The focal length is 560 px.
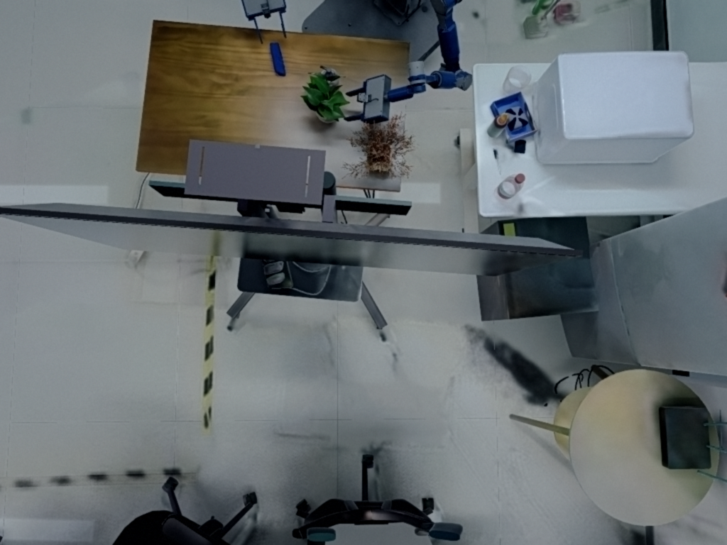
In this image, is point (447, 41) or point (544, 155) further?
point (544, 155)

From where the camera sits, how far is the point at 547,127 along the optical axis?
205.4cm

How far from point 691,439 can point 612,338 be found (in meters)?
0.466

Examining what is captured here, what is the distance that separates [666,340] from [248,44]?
6.251 ft

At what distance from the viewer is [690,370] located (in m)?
1.865

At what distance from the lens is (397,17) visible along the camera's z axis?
8.594ft

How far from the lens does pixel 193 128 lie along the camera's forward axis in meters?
2.152

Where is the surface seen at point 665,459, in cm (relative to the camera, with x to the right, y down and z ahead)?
(113.7, 70.4, 210.2)

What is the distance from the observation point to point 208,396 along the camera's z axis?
277.6 centimetres

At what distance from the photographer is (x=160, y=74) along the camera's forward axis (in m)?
2.170

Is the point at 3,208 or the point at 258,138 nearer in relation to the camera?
the point at 3,208

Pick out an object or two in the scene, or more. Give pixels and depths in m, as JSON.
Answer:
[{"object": "storage box", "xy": [594, 125], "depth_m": 1.925}, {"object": "plastic bottle", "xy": [500, 192], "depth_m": 2.066}, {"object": "potted green plant", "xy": [321, 98], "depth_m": 2.018}, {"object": "router", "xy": [676, 434], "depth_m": 2.100}, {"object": "tumbler", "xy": [511, 86], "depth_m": 2.110}]

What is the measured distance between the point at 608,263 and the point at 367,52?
1285 millimetres

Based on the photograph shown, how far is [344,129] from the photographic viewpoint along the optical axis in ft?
7.130

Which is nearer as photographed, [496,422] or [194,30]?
[194,30]

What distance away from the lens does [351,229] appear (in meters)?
1.206

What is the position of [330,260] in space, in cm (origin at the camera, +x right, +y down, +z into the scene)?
(-10.1, -3.6, 170.2)

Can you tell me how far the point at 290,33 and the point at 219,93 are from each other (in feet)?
1.216
